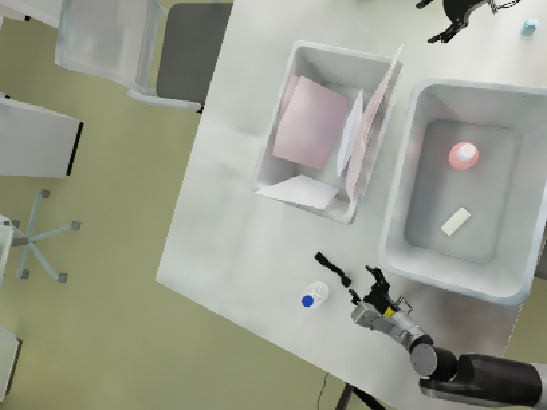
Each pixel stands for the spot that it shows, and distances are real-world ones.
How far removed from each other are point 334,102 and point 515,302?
65.2 centimetres

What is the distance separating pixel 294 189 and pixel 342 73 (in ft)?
1.191

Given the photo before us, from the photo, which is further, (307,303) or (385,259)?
(307,303)

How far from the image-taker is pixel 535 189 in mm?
778

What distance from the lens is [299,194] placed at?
93.3cm

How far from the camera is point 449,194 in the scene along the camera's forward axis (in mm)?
1037

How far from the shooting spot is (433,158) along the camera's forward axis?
104.9 cm

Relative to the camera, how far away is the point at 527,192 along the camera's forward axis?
82.6cm

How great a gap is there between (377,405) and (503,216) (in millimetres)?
1177

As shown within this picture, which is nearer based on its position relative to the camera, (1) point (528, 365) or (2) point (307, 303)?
(1) point (528, 365)

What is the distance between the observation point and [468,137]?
3.325 feet

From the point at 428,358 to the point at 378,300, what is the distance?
0.608 ft

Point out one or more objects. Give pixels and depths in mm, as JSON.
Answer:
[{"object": "storage bin", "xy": [433, 118], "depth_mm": 1035}]

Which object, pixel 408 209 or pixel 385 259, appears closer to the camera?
pixel 385 259

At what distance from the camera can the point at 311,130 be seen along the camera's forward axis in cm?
104.3

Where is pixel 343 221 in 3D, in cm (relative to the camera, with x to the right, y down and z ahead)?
(17.5, 3.8, 92.2)

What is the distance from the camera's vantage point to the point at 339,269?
1.176 metres

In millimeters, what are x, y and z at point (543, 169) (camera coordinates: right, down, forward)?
(546, -73, 753)
